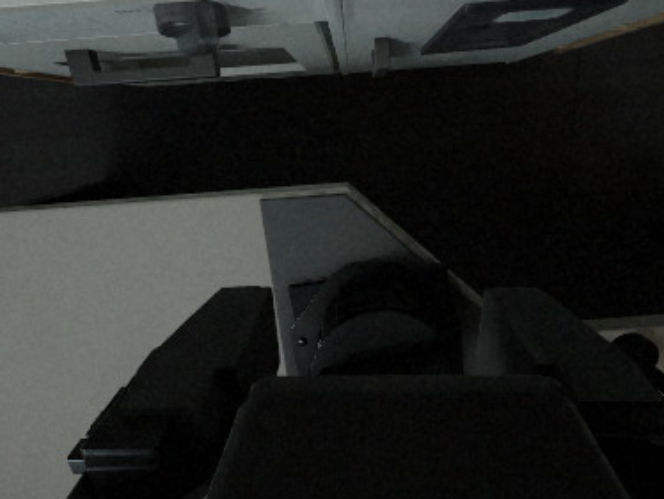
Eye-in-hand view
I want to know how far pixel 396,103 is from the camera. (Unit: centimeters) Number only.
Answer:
72.0
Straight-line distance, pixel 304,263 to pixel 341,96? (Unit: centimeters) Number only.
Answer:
46.1
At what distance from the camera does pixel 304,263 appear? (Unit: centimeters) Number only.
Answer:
35.3
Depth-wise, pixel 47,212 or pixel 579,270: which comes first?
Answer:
pixel 47,212
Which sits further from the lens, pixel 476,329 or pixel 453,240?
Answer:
pixel 453,240
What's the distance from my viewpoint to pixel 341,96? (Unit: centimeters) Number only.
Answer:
72.2
